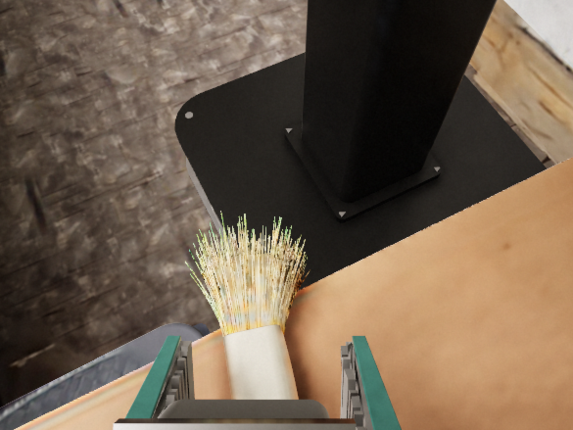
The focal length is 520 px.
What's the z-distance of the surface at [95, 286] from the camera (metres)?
1.078 metres.
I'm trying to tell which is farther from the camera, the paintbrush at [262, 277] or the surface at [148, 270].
The surface at [148, 270].
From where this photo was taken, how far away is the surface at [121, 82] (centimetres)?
132.3 centimetres.
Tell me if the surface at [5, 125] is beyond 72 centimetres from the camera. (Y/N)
Y.
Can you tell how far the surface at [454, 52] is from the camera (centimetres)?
52.5 centimetres.
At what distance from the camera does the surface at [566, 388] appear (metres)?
0.179 metres.
